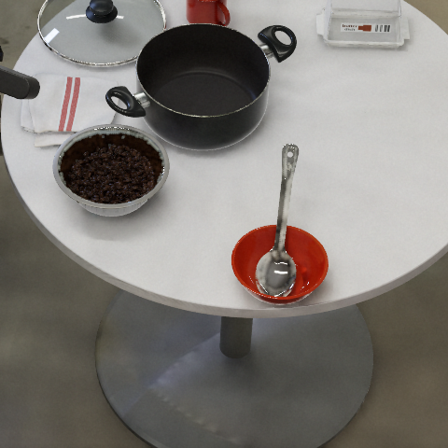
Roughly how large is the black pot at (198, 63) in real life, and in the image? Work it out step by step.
Physical size ≈ 25.5 cm
Edges: (145, 43), (266, 104)
Size in the image = √((266 − 145)² + (104 − 43)²) = 136 px
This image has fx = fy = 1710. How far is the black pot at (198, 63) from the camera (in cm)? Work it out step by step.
Distance from the camera = focal length × physical size / size in the image = 1710 × 25.5 / 136 = 320.6 cm
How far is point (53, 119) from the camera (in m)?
3.102
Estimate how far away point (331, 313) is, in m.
3.774
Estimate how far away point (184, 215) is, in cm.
298.5
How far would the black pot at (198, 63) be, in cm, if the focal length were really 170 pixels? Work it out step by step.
Distance from the camera = focal length × physical size / size in the image = 170 × 25.5 / 136 = 31.9 cm
